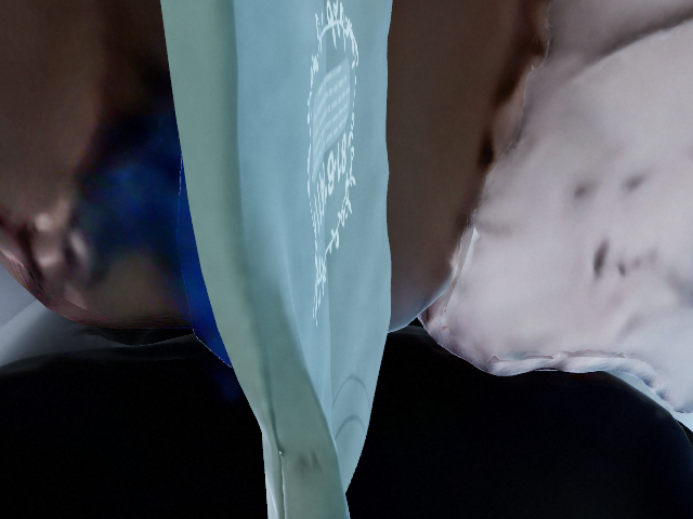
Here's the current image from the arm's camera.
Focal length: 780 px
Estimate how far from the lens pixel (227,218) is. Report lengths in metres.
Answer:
0.092 metres.
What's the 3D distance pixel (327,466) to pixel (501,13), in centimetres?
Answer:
38.7 centimetres.
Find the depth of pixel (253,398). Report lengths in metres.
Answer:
0.099 metres.
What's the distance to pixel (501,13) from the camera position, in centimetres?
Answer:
43.7 centimetres.
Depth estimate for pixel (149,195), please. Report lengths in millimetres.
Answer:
355 millimetres.
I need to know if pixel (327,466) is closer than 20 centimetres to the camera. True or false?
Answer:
True.
